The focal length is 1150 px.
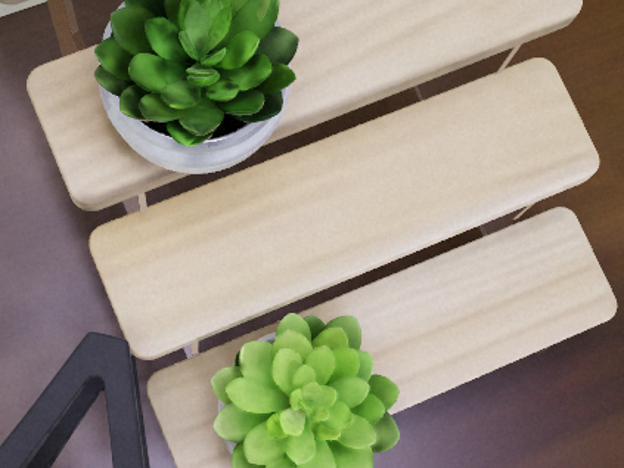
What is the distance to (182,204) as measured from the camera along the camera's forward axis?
437 millimetres

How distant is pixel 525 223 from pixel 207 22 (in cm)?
20.8

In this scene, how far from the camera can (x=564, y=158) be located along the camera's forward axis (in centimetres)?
45.7

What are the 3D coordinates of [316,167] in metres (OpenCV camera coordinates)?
(0.002, -0.026, 0.445)

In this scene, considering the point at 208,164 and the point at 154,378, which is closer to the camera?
the point at 208,164

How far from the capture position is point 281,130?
1.316 ft

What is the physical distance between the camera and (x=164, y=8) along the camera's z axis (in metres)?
0.357

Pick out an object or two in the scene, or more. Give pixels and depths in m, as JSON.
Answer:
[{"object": "dark green succulent", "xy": [205, 76], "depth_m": 0.332}, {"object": "light green succulent", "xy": [312, 433], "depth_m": 0.418}]

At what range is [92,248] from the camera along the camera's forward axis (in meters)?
0.430

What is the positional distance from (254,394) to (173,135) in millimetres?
119

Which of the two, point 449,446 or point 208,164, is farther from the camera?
point 449,446

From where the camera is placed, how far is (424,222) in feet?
1.460

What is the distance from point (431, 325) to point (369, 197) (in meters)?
0.071

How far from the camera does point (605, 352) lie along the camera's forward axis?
545 millimetres

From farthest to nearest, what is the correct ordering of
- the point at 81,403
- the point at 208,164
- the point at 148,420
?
the point at 148,420, the point at 81,403, the point at 208,164

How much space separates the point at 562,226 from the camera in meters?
0.500

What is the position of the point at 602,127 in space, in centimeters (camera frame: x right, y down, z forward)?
(14.4, -5.3, 57.1)
